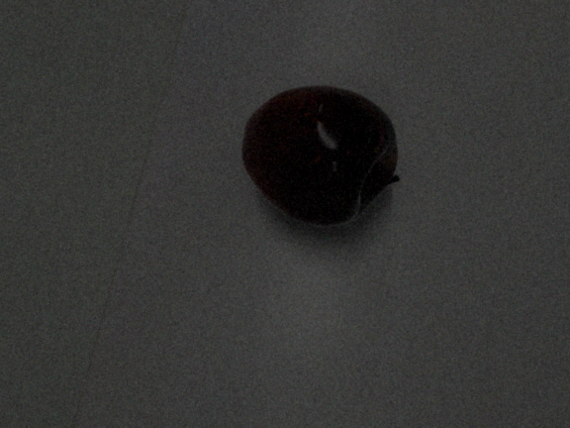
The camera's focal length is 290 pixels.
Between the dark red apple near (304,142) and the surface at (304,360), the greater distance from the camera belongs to the surface at (304,360).
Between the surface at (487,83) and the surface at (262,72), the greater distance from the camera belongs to the surface at (262,72).
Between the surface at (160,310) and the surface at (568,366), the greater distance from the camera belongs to the surface at (160,310).
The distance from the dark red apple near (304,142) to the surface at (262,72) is 14.8 centimetres.
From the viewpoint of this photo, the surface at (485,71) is 22.0 centimetres away.
